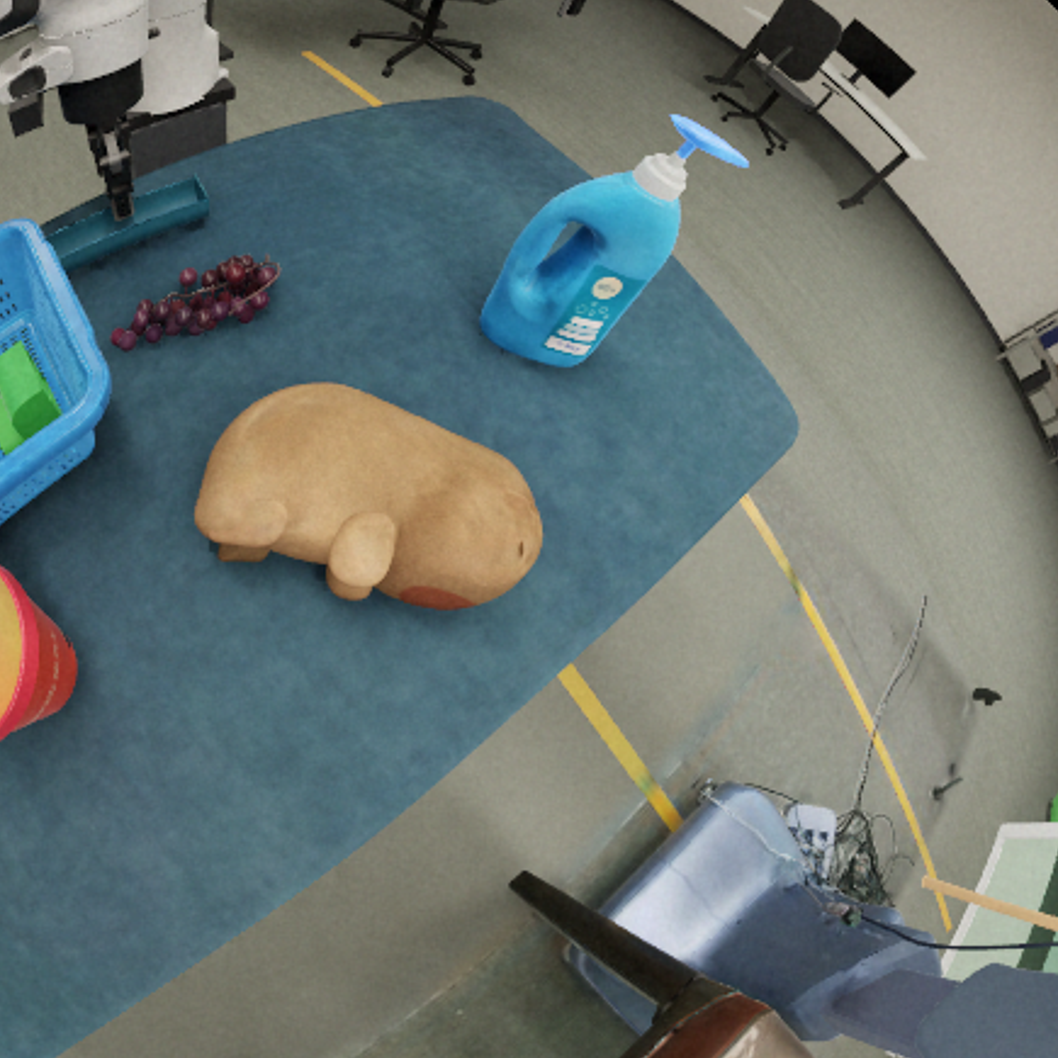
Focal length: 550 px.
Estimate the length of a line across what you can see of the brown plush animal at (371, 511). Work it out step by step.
Physical size ≈ 13.7 cm
Endpoints: (345, 598), (403, 411)
Size in the image = √((403 - 345)² + (598 - 411)²) = 196 px
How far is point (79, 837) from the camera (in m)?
0.295
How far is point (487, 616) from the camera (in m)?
0.437
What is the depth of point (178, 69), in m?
0.400
